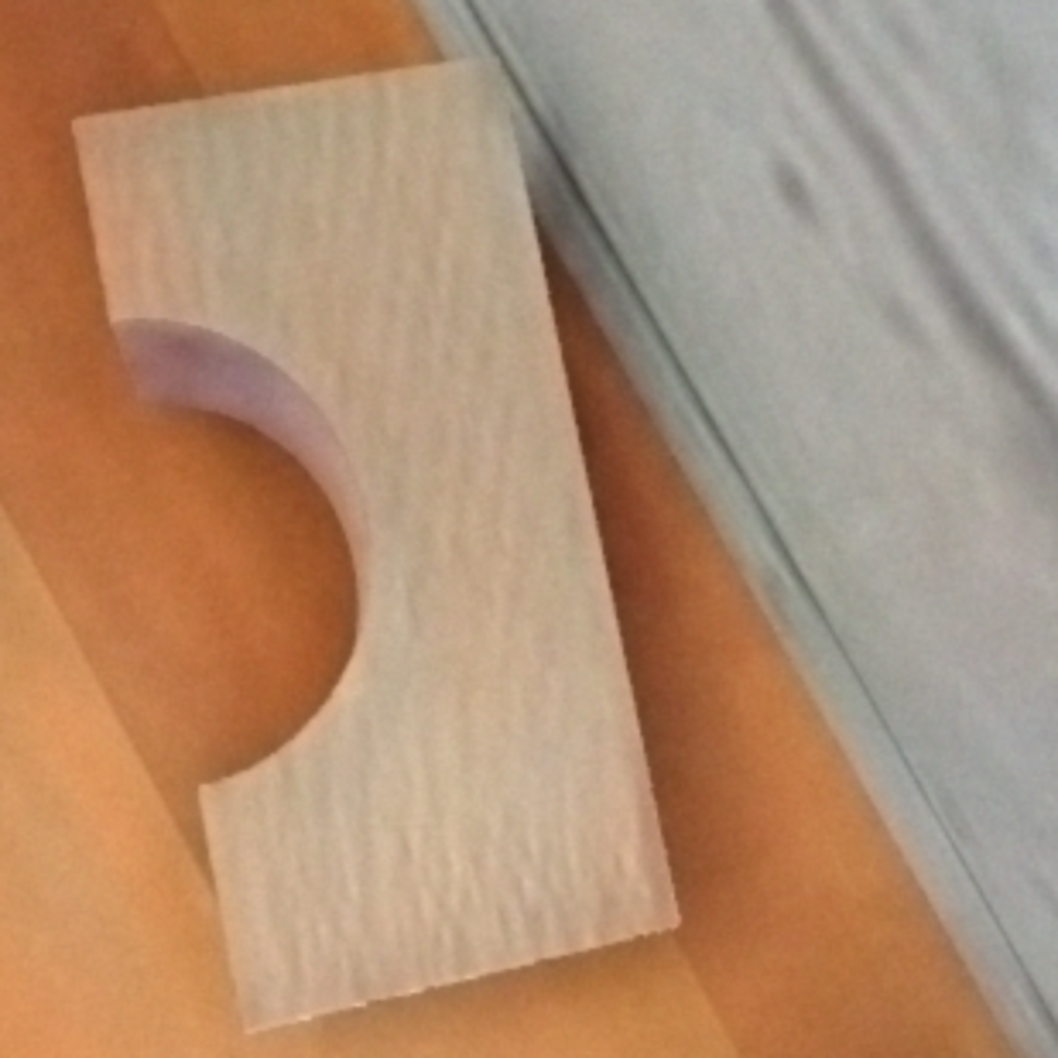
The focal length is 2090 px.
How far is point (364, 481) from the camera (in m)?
0.138
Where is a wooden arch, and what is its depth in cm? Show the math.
Location: (470, 840)
Edges: (293, 86), (461, 978)
Apparent size = √((461 − 293)² + (978 − 86)²) = 908 px
Actual size ≈ 6.0 cm
Depth = focal length × actual size ÷ apparent size = 2090 × 6.0 ÷ 908 = 13.8 cm
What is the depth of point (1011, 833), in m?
0.141
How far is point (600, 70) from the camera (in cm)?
13.8
